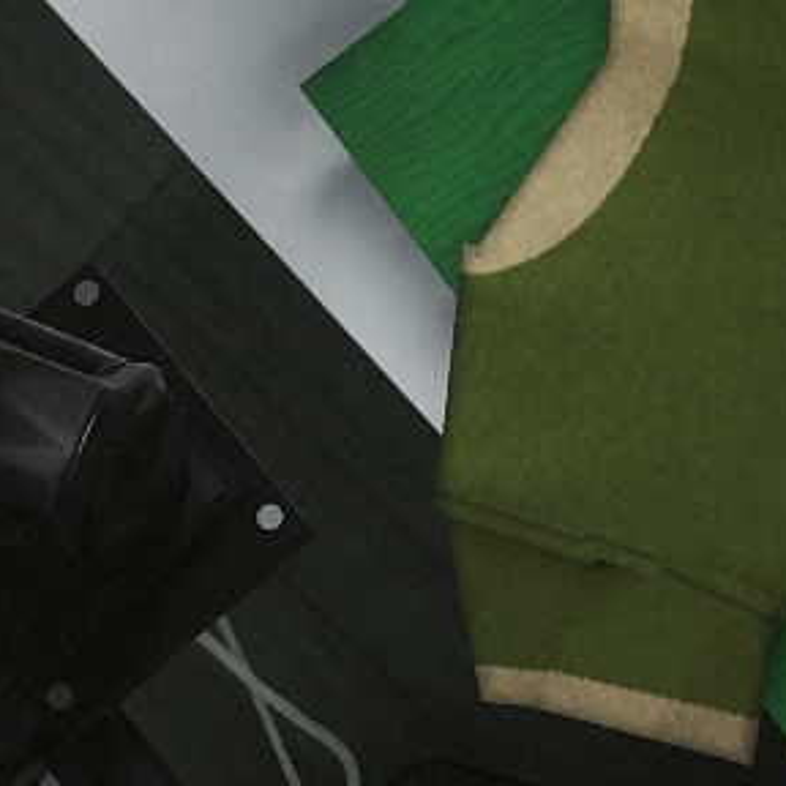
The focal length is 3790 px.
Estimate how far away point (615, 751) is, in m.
2.037
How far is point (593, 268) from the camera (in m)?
1.236
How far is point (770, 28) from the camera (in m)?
1.240
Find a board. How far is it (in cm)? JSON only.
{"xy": [416, 118], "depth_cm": 126.2}
